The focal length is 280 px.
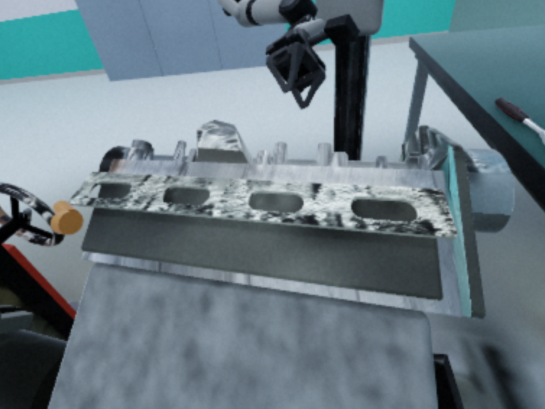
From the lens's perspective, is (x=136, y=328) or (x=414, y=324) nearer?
(x=414, y=324)

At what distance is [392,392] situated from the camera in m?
0.243

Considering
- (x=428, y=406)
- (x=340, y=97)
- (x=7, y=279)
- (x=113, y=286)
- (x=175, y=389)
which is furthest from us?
(x=340, y=97)

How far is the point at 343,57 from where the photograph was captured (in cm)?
83.3

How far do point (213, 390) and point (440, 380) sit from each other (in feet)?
2.603

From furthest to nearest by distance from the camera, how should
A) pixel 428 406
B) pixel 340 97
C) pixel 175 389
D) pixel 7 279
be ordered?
pixel 340 97 > pixel 7 279 > pixel 175 389 > pixel 428 406

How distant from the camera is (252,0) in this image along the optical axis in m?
0.588

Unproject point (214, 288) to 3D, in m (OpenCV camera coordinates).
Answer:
(-0.058, 0.073, 0.278)

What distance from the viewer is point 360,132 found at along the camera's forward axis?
3.289 feet

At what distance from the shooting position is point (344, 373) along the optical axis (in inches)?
9.83

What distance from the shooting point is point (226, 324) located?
0.271 meters

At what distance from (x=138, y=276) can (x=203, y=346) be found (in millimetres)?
94

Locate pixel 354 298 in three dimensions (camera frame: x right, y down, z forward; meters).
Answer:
(0.064, 0.070, 0.248)

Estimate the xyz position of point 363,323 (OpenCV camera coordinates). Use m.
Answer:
(0.071, 0.090, 0.253)

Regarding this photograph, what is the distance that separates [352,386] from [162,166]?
26.4 centimetres

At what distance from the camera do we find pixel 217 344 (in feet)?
0.882

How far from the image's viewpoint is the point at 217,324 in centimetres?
27.2

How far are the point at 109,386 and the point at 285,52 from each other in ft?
1.528

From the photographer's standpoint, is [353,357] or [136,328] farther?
[136,328]

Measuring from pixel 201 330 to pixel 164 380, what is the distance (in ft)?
0.168

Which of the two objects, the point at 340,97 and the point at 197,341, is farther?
the point at 340,97

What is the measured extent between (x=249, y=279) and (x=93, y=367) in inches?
6.81

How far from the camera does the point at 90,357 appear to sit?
286mm
